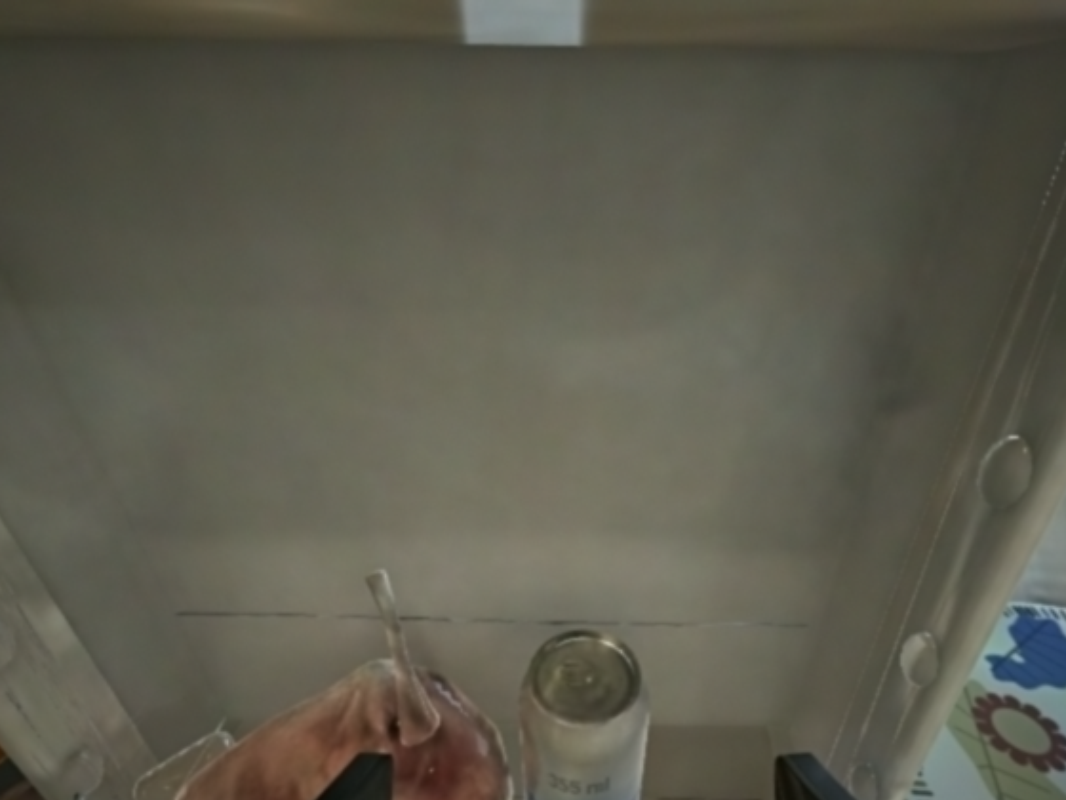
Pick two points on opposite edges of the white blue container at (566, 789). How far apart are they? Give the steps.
Physical span ~ 6.0 cm
Edges: (522, 748), (644, 748)
Span in the image = 644 - 522 = 122 px
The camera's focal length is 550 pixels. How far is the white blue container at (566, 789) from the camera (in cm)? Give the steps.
Depth = focal length * physical span / span in the image = 550 * 6.0 / 122 = 27.0 cm
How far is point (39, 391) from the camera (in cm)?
24.7
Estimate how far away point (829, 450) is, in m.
0.27
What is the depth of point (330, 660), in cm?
34.7
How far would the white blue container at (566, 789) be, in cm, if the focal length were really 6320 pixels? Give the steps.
Depth = focal length * physical span / span in the image = 6320 * 6.0 / 122 = 310.8 cm
